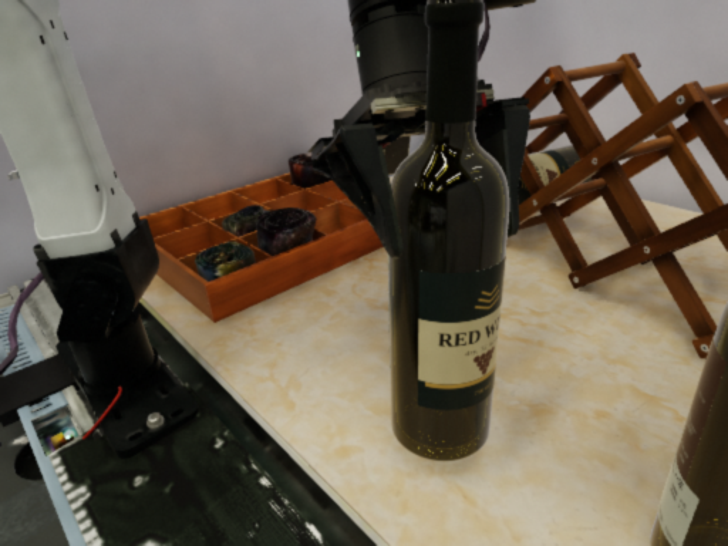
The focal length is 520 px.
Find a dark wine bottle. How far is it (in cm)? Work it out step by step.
Position in the image: (428, 363)
Edges: (399, 228), (507, 232)
Size in pixels = √((507 - 399)² + (232 - 228)²) = 108 px
True size ≈ 6.4 cm
Depth = focal length × true size / size in pixels = 520 × 6.4 / 108 = 30.8 cm
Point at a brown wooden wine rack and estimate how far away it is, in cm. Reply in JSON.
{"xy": [582, 275], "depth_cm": 59.4}
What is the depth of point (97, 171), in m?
0.390
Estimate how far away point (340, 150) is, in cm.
31.5
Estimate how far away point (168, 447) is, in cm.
41.7
